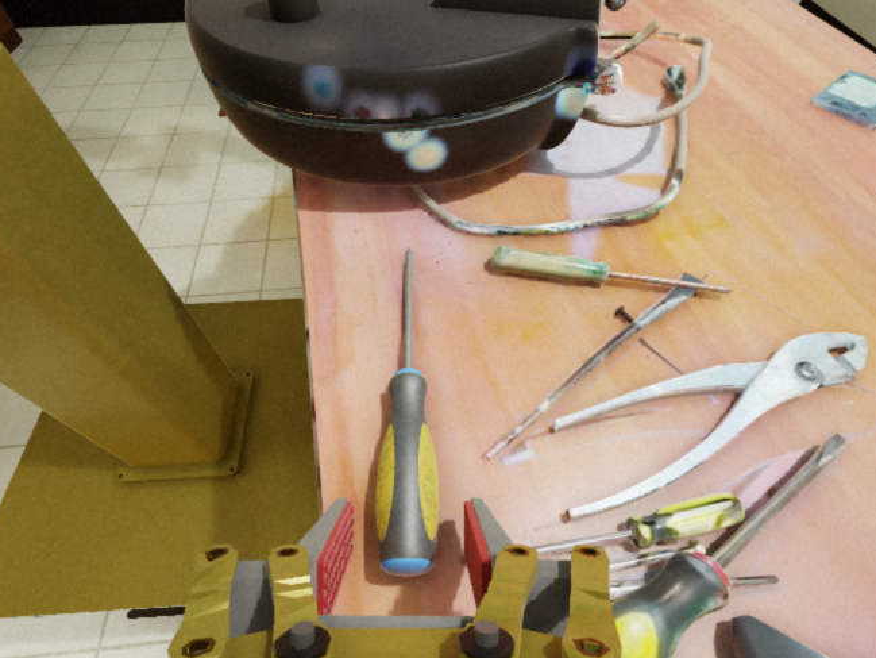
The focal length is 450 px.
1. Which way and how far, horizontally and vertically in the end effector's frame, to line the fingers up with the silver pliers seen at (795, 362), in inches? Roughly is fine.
8 in right / 3 in up.
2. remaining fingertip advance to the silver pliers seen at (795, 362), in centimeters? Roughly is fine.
5 cm.
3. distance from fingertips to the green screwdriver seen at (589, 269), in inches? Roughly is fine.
7 in.
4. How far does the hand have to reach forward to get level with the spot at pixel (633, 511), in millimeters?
23 mm.
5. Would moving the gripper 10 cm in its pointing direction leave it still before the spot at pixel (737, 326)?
Nope.
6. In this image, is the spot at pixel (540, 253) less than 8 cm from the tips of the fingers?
Nope.
